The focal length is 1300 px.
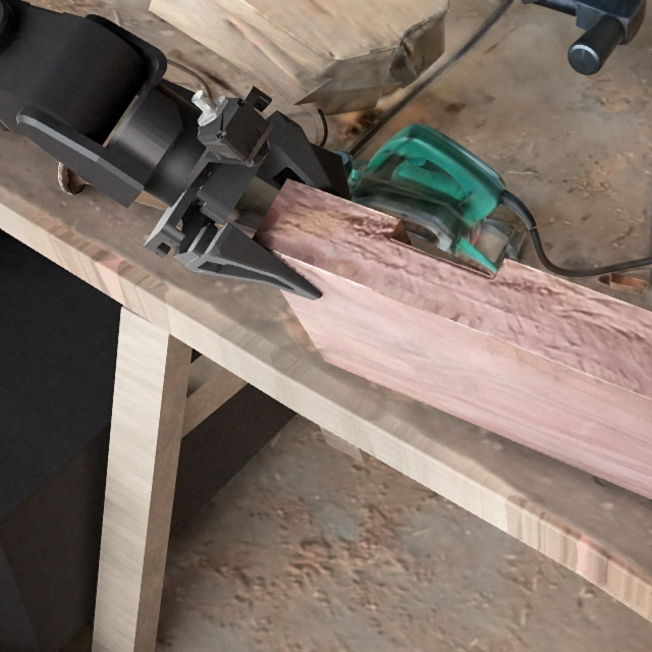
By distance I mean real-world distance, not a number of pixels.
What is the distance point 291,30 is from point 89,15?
3.182ft

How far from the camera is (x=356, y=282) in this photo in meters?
0.722

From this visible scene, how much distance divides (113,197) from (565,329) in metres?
0.274

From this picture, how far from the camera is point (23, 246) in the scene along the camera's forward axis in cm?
128.8

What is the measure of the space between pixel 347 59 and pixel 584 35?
0.786 metres

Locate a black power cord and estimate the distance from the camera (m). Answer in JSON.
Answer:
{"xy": [560, 270], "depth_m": 1.561}

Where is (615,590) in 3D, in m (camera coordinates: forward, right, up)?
(0.804, 0.179, -0.164)

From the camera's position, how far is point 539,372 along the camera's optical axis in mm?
702

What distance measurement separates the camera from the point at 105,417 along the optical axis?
1123mm

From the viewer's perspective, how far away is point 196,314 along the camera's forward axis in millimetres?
953

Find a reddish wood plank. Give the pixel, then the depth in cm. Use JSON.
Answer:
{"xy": [489, 361], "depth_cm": 72.8}

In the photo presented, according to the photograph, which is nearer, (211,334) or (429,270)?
(429,270)

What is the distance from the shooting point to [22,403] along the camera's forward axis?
3.735 ft

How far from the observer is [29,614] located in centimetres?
113.8

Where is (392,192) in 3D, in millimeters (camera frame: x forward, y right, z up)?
(1577, 81, 163)

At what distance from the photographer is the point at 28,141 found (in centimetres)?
111.3

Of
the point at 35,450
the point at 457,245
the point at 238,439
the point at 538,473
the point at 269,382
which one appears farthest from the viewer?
the point at 457,245

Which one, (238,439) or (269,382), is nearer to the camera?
(269,382)

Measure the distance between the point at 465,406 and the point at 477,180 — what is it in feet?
2.402
